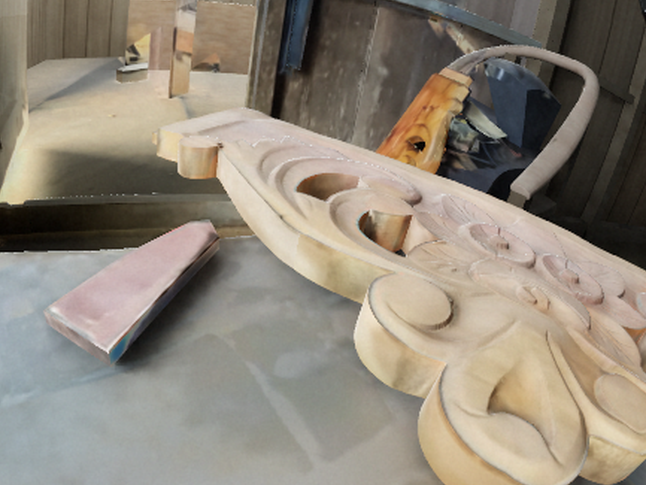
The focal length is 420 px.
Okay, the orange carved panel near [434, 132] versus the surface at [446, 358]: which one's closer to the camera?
The surface at [446, 358]
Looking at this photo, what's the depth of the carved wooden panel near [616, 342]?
17.7 centimeters
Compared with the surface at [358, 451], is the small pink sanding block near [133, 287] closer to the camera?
No
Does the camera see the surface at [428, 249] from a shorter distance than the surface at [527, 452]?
No
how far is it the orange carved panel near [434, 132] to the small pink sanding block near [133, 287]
69.6 centimeters
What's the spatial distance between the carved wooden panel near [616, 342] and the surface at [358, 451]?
14.9 centimeters
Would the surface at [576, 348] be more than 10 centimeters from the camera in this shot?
Yes
